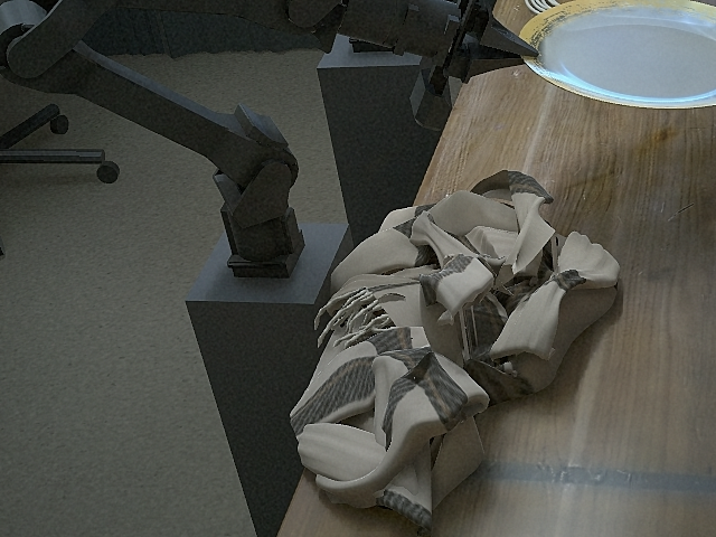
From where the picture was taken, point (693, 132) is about 4.5 ft away.
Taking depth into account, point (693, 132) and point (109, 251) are 6.2 ft apart.
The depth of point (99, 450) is 8.0 ft.
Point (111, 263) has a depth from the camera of 9.7 ft.
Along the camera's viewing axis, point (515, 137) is 4.7 ft out.
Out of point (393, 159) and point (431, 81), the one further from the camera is point (393, 159).
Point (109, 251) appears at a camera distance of 9.9 ft.
